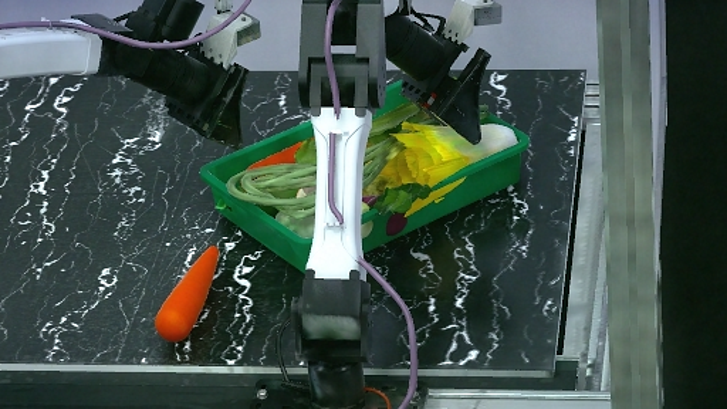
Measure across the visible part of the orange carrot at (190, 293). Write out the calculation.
Physical size ≈ 3.8 cm
Opposite edges: (177, 285), (204, 301)
Size in pixels = sqrt((204 - 177)^2 + (301 - 285)^2) = 31 px
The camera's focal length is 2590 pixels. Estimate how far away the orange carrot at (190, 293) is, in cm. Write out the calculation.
Depth = focal length * physical size / size in pixels = 2590 * 3.8 / 31 = 317.5 cm
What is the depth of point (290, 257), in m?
3.211
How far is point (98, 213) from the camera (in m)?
3.365
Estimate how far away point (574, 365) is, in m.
3.018
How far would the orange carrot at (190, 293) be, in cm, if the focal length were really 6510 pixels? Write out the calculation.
Depth = focal length * physical size / size in pixels = 6510 * 3.8 / 31 = 798.0 cm
